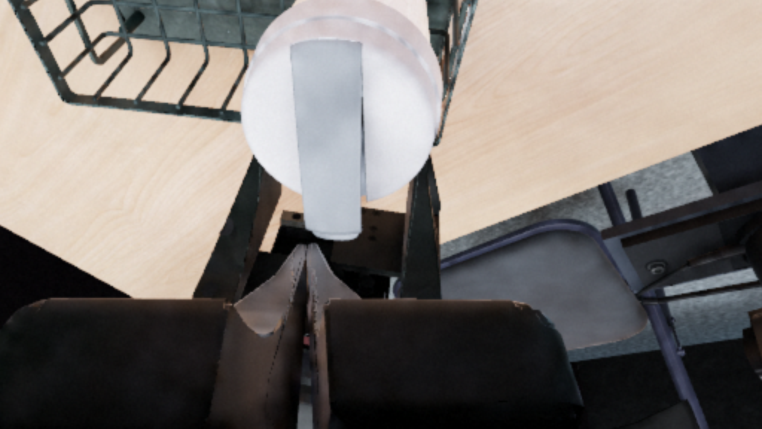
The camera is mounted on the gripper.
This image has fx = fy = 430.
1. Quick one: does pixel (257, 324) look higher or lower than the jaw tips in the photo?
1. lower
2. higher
1.
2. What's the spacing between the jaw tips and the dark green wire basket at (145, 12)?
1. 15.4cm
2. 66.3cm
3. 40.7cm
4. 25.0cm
4.
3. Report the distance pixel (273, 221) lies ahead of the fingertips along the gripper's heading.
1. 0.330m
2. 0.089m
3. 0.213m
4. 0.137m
3.
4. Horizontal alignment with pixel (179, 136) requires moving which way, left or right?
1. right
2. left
2.
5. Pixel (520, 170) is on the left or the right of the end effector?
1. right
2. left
1.
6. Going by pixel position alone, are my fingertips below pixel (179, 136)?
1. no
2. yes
2.
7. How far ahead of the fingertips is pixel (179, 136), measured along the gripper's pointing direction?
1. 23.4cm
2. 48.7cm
1.
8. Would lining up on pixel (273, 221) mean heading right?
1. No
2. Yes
1.
